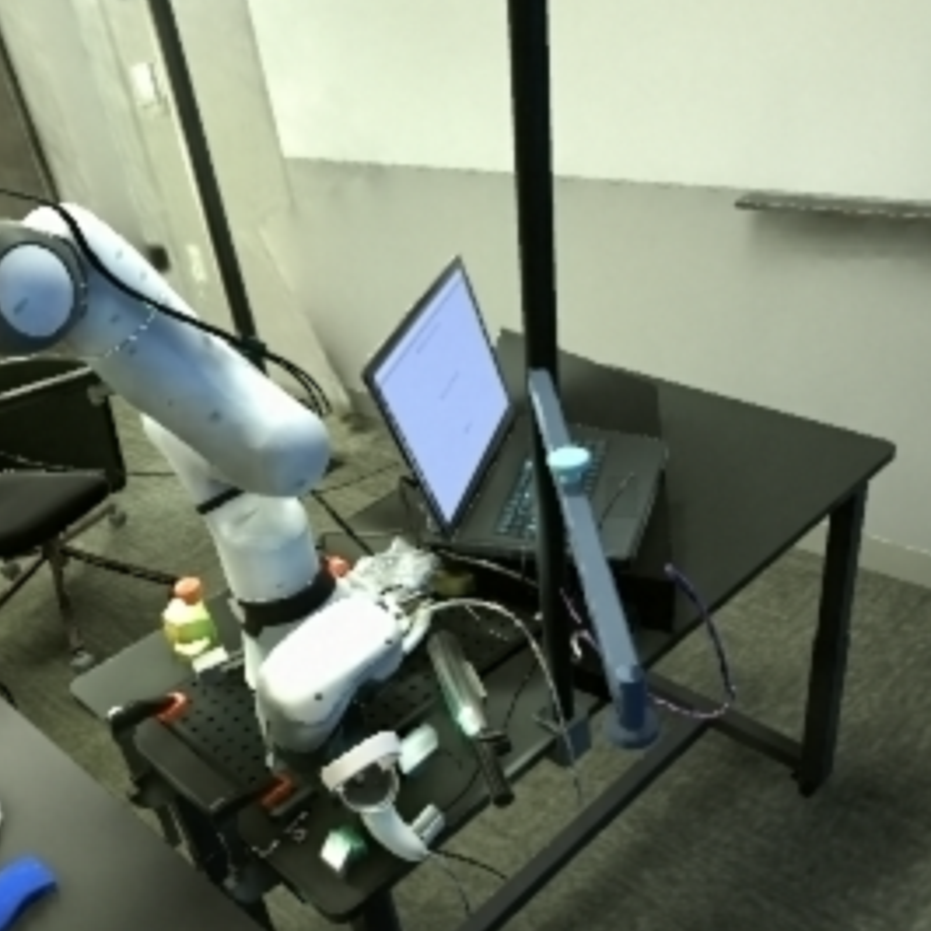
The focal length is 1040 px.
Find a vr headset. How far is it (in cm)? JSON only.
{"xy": [351, 663], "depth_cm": 107.3}
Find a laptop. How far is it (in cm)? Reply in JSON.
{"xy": [463, 411], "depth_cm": 151.3}
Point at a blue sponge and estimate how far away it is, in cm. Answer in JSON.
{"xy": [5, 904], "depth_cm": 119.9}
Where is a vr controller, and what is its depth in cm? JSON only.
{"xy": [376, 778], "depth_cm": 108.2}
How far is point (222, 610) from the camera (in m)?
1.545
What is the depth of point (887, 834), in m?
2.029
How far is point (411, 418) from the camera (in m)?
1.360
